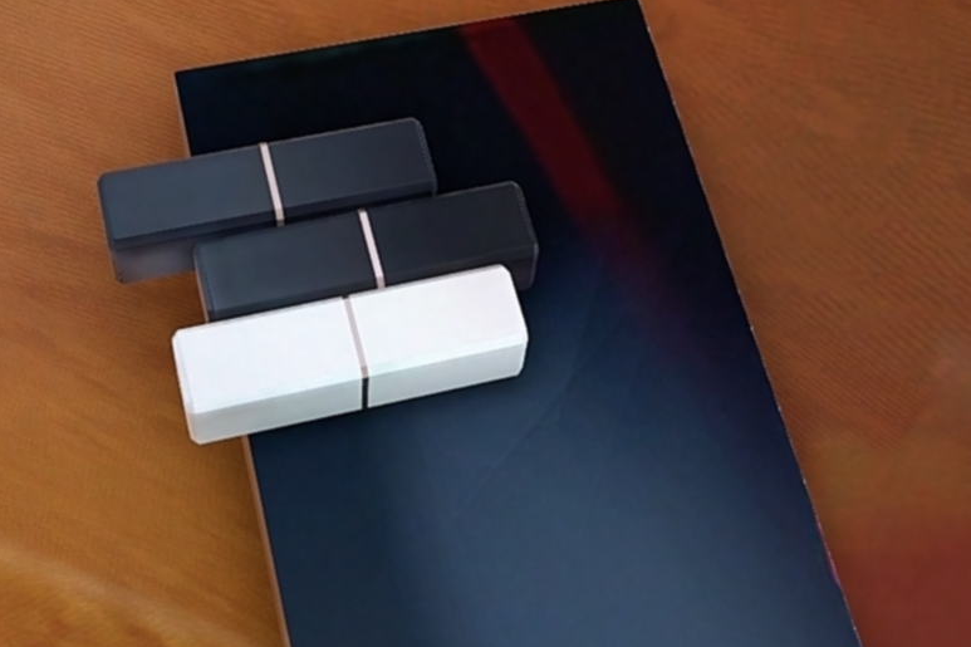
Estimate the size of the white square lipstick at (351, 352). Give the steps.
Physical size ≈ 7.6 cm
Edge pixels: (181, 388), (522, 316)
Size in pixels = sqrt((522 - 181)^2 + (388 - 316)^2) = 349 px
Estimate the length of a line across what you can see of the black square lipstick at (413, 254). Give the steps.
Physical size ≈ 7.6 cm
Edge pixels: (199, 295), (533, 232)
Size in pixels = sqrt((533 - 199)^2 + (295 - 232)^2) = 340 px
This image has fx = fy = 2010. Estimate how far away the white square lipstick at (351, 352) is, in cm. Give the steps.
Distance = focal length * physical size / size in pixels = 2010 * 7.6 / 349 = 43.8 cm
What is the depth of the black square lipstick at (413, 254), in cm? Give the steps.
Distance = focal length * physical size / size in pixels = 2010 * 7.6 / 340 = 44.9 cm
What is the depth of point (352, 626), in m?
0.429
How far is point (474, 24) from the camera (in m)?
0.512
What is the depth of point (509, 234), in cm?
45.9
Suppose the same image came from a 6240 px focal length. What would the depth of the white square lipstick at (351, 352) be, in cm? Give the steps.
Distance = focal length * physical size / size in pixels = 6240 * 7.6 / 349 = 135.9 cm
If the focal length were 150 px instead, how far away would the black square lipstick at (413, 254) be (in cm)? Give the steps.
Distance = focal length * physical size / size in pixels = 150 * 7.6 / 340 = 3.4 cm
